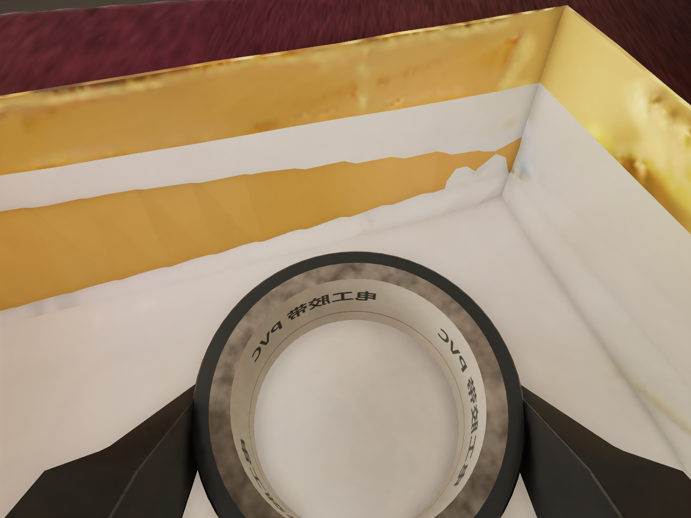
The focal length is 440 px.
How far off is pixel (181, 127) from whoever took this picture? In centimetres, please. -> 11.7 centimetres
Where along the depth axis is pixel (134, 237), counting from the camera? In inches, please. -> 5.1 inches
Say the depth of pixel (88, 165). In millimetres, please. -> 119 millimetres
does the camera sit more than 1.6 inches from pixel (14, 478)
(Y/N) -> Y
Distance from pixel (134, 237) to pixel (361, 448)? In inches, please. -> 3.4 inches
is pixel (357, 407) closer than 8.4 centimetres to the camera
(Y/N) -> N
